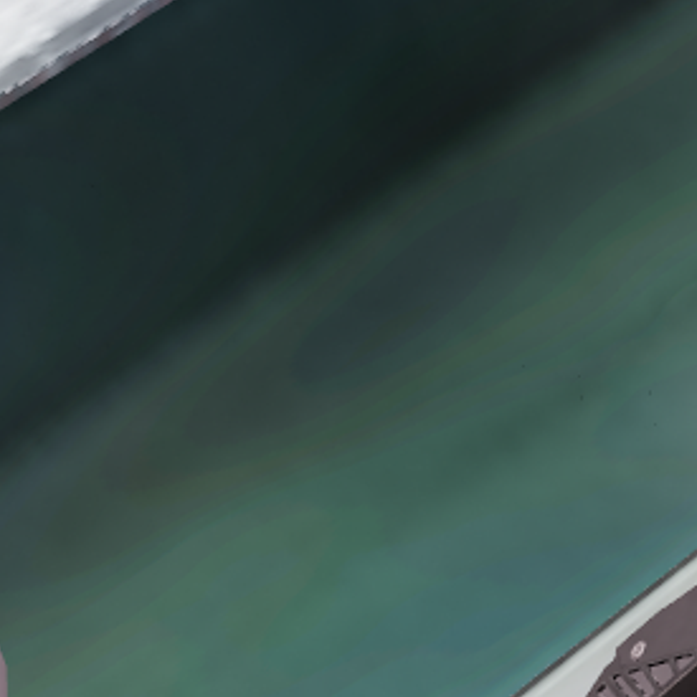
1. How far does the camera sit from pixel (257, 533)?
Roughly 4.0 feet.
2. From the camera, how far is pixel (642, 166)?
Roughly 4.4 feet.
3. Using depth, how far is pixel (391, 429) from pixel (688, 538)?
Roughly 0.4 feet.
4. Give me the depth of pixel (181, 264).
Roughly 4.4 feet.
5. Using depth, how far is pixel (257, 533) from pixel (541, 528)?
Roughly 0.3 feet.
